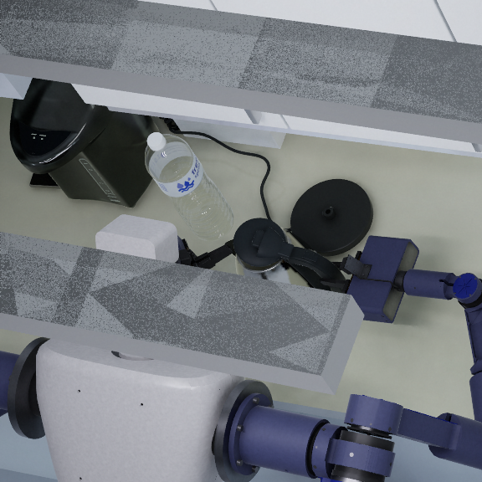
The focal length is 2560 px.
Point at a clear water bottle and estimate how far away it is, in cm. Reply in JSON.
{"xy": [183, 185], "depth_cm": 464.9}
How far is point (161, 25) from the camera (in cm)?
281.8
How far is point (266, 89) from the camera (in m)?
2.674
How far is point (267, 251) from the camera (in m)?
4.496
